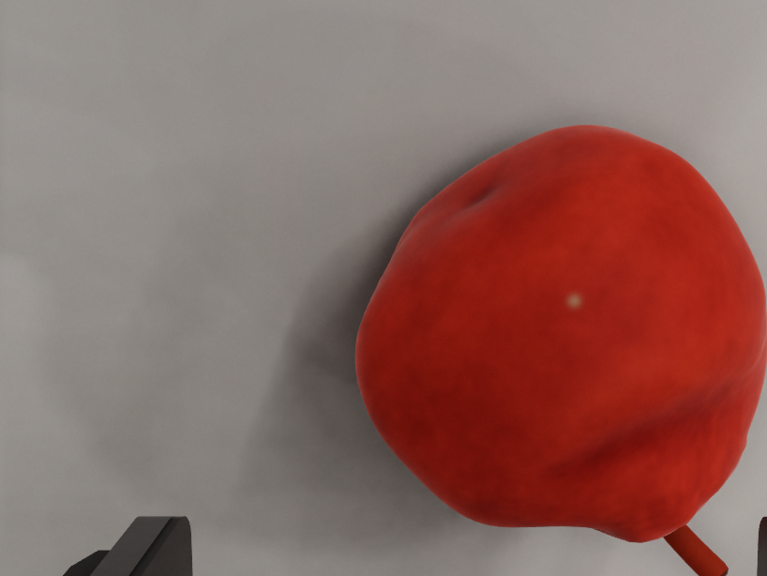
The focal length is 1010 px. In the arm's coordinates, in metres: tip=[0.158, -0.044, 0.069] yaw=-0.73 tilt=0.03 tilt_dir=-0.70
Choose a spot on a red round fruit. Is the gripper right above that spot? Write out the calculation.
Red round fruit: pixel (485, 342)
Where the gripper would land: (471, 495)
Error right in the picture ≈ 0.002 m
Error up in the picture ≈ 0.032 m
Picture right, in the arm's axes = (cos(yaw), sin(yaw)) = (cos(-0.73), sin(-0.73)) = (0.745, -0.667)
Picture up, in the arm's axes = (-sin(yaw), cos(yaw)) = (0.667, 0.745)
Move = error right × picture right + error up × picture up = 0.002 × (0.745, -0.667) + 0.032 × (0.667, 0.745) = (0.023, 0.023) m
Target = tip + move = (0.158, -0.044) + (0.023, 0.023) = (0.181, -0.021) m
Length of the move = √(0.023² + 0.023²) = 0.033 m
Lined up (within 0.02 m)? 0.033 ≥ 0.02, so no
